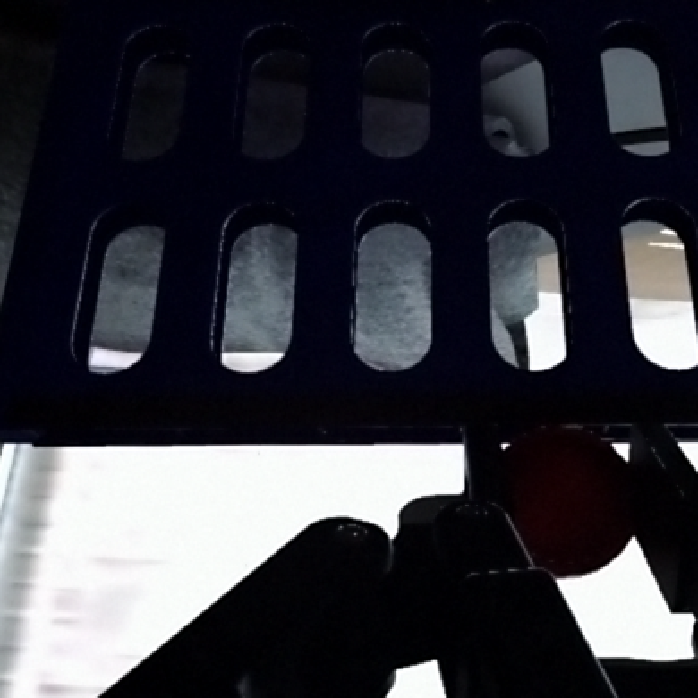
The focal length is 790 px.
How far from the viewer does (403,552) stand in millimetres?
120

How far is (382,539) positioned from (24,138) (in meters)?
0.341

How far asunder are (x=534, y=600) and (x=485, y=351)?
0.103 meters

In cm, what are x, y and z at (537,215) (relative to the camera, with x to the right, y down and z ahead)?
(5.2, -3.6, 21.6)

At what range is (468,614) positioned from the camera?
0.093m

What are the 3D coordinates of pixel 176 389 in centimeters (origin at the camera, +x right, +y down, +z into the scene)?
(-4.0, 1.0, 19.2)

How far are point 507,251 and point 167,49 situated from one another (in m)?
0.250

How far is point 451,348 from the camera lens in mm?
190

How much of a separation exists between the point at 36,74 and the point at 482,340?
27.7 cm

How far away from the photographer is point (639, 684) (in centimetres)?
8.5

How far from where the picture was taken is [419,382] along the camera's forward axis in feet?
0.613

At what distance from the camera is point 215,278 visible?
0.204 meters

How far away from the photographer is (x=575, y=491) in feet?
0.531

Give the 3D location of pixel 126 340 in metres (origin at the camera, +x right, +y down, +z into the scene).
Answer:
(-0.141, -0.004, 0.527)

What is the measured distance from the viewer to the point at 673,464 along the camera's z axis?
137 millimetres

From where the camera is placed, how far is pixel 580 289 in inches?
7.61
